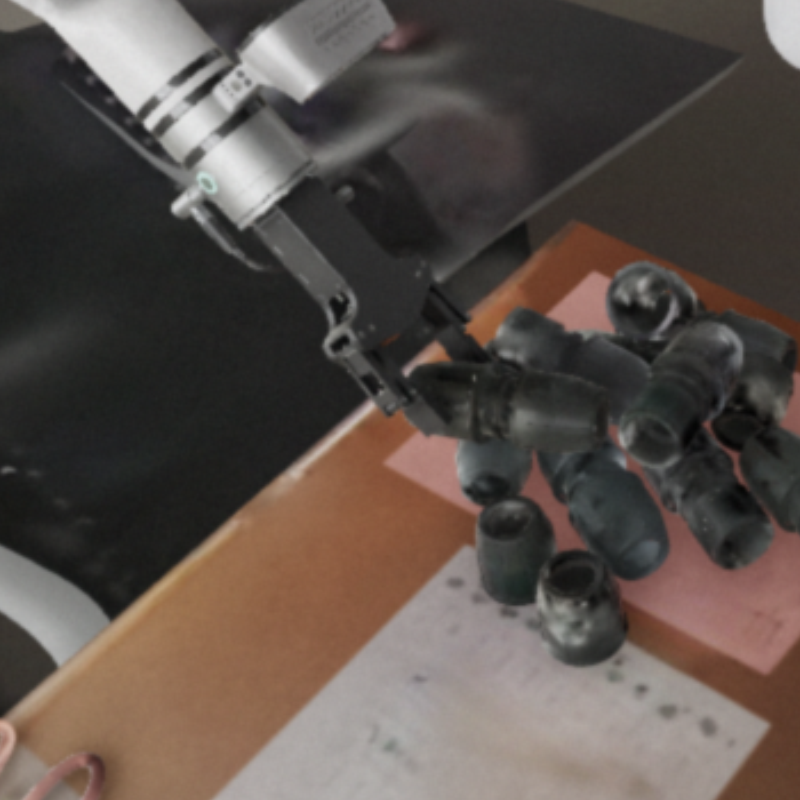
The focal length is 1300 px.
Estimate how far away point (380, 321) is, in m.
0.70
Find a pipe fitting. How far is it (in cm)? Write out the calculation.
Location: (700, 385)
Edges: (649, 366), (710, 418)
Size in pixels = sqrt((710 - 649)^2 + (418 - 366)^2) = 80 px
Real size ≈ 4.6 cm
Distance = focal length * real size / size in pixels = 1300 * 4.6 / 80 = 74.7 cm
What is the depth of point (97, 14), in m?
0.66
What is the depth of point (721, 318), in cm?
80.0
